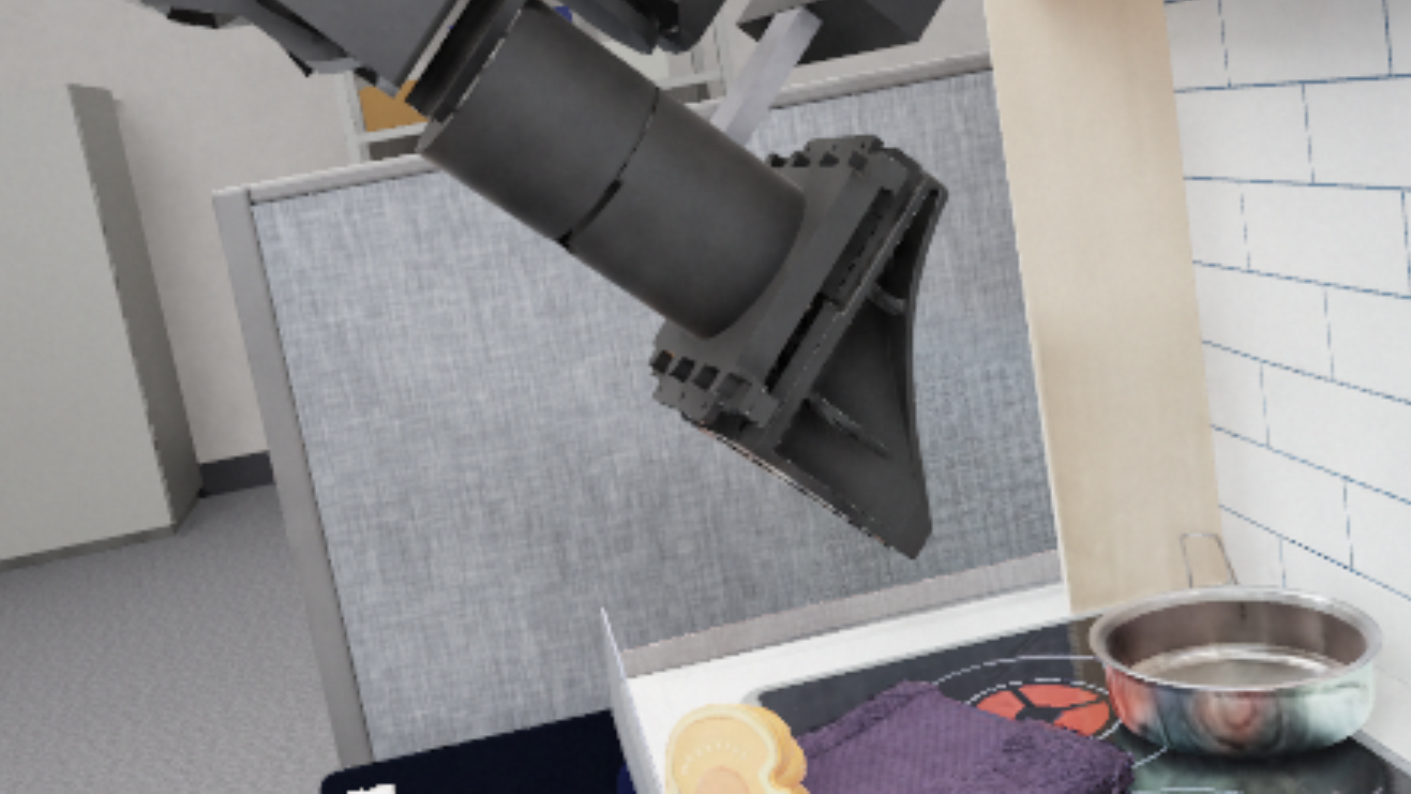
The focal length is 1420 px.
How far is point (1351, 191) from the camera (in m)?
0.50
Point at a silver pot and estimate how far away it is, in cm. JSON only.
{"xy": [1200, 660], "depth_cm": 56.0}
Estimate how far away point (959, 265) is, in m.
0.73
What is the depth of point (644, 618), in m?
0.74
